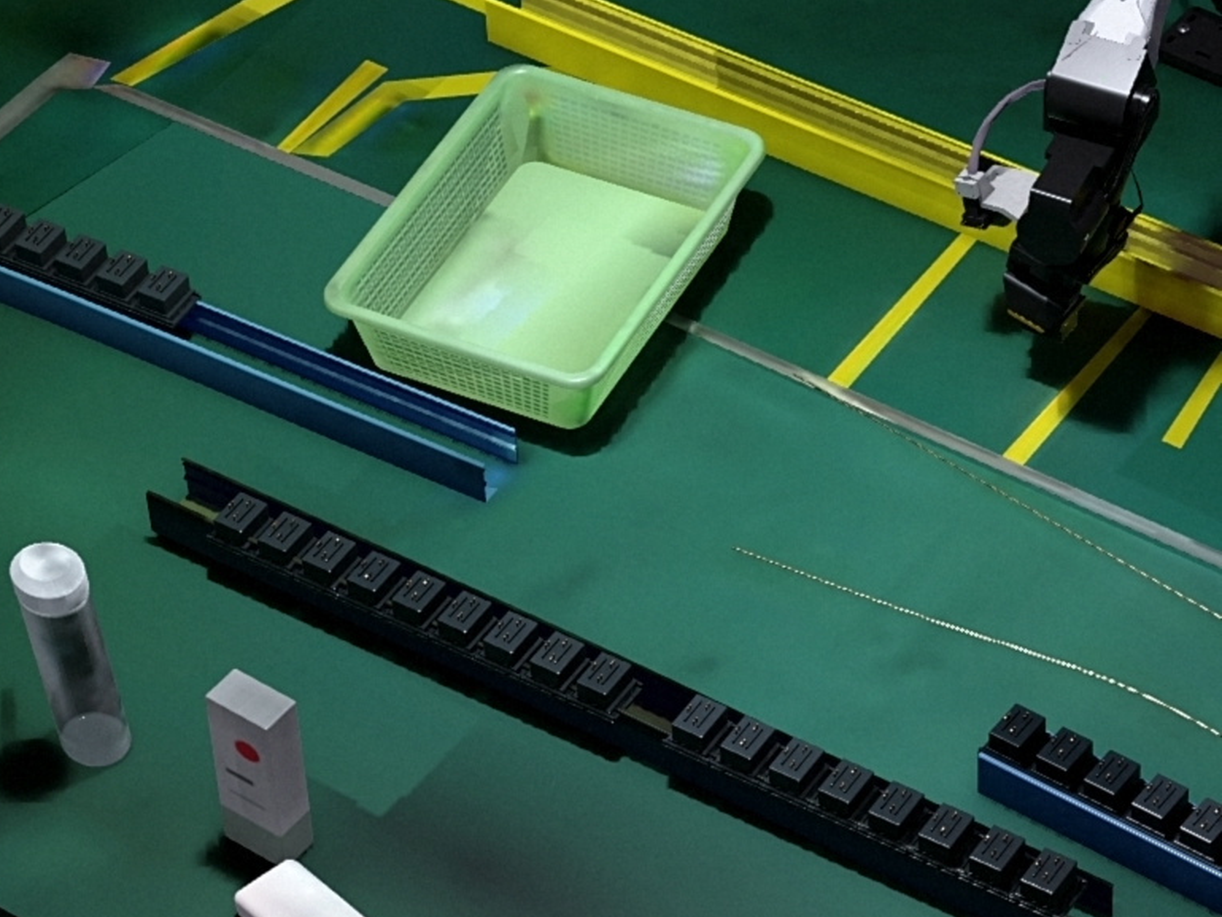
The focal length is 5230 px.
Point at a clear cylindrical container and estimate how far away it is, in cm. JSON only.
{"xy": [53, 630], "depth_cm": 400.9}
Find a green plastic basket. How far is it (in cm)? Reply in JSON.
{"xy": [536, 221], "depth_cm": 456.1}
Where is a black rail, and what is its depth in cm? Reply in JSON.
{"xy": [488, 626], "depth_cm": 414.2}
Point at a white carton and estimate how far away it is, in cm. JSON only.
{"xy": [266, 811], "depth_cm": 400.0}
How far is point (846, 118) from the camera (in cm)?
459.5
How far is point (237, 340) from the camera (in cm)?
446.4
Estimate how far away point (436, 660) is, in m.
4.181
